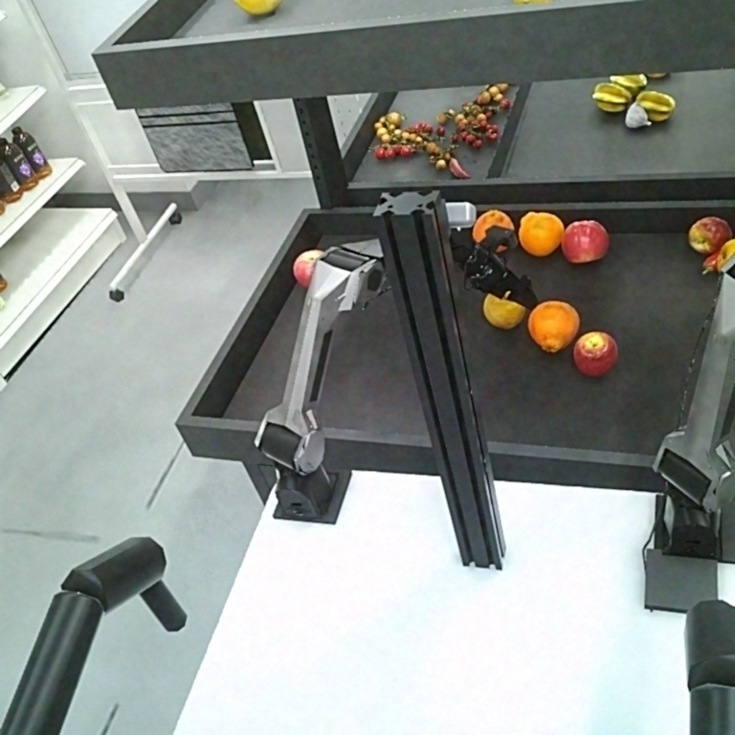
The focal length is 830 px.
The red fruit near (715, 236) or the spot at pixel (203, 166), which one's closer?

red fruit near (715, 236)

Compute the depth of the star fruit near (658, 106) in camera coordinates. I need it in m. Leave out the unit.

2.1

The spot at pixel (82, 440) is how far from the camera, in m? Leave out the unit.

2.8

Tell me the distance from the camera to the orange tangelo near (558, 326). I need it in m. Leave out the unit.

1.6

